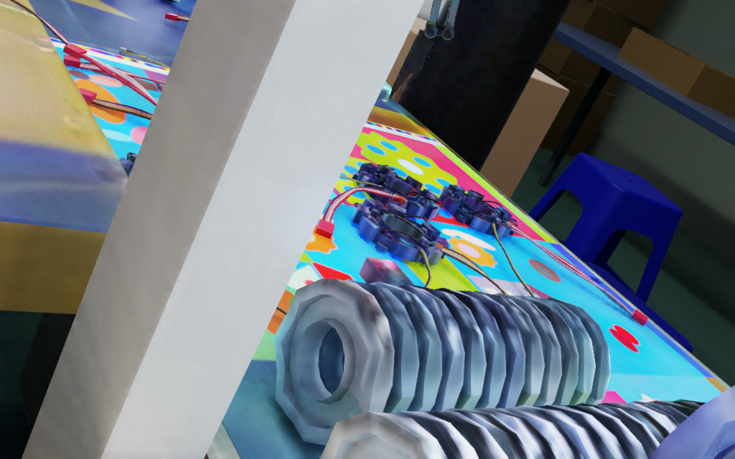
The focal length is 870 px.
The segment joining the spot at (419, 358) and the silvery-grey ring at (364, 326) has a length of 2.8 cm.
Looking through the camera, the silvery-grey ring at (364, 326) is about 30.4 cm away.
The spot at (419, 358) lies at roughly 31.7 cm from the camera.
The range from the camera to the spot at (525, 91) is 188.4 cm.
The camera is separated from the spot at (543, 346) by 36.7 cm.
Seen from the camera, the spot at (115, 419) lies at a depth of 26.8 cm.
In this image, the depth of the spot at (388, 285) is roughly 33.8 cm.
